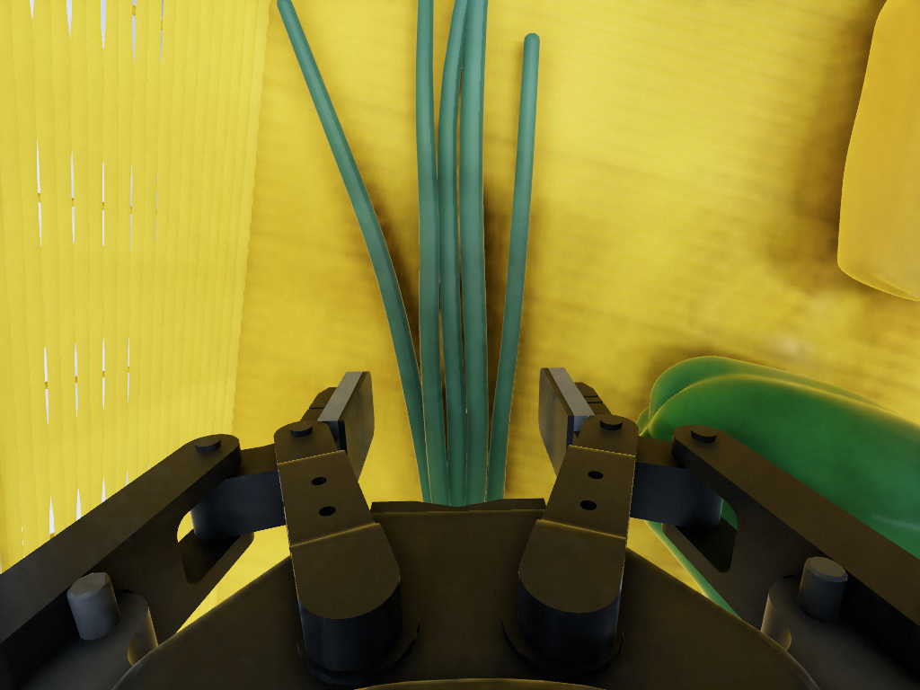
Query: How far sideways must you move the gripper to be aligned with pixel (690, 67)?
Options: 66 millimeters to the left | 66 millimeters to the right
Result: 66 millimeters to the right
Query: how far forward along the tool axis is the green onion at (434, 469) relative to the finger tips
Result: 8 millimeters.
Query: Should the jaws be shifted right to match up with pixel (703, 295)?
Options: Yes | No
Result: Yes
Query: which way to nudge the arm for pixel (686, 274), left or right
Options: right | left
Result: right
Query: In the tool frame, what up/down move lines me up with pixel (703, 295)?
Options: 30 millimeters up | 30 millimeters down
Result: 30 millimeters up
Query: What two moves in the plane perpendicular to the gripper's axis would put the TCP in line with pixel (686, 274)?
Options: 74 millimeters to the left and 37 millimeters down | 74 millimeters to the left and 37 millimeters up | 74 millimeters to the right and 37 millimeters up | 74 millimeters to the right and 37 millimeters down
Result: 74 millimeters to the right and 37 millimeters up
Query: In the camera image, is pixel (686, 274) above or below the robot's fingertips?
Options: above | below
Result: above
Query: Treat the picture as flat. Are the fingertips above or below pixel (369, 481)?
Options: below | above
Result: above
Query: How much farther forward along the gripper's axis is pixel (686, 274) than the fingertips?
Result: 17 millimeters.
